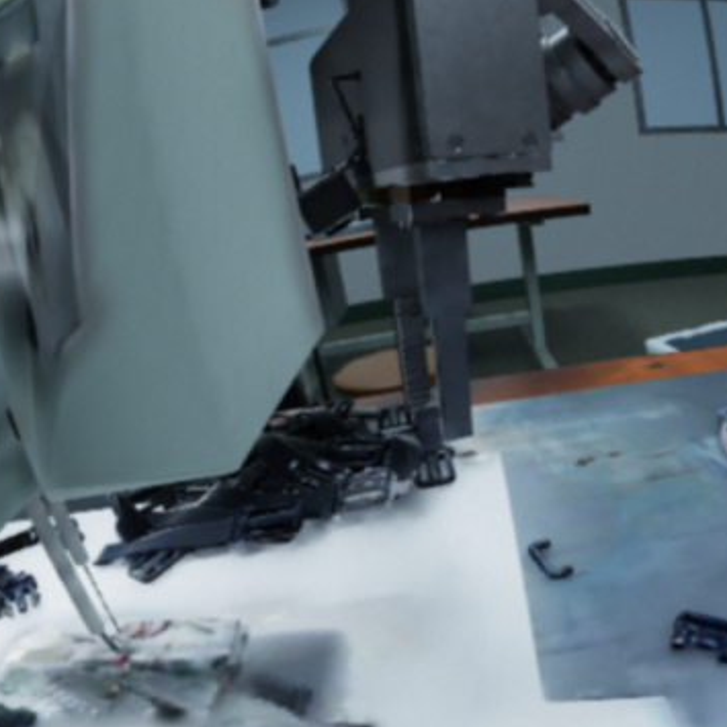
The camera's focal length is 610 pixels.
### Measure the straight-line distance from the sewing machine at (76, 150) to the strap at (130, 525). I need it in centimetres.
Approx. 29.8 cm.

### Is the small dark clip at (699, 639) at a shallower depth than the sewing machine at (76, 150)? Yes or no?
No.

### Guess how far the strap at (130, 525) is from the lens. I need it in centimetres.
Approx. 34.9 cm.

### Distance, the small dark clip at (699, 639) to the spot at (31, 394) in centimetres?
Approx. 21.9 cm.

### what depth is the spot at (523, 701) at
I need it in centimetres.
Approx. 17.8 cm.

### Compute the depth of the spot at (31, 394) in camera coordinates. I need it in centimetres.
Approx. 11.6 cm.

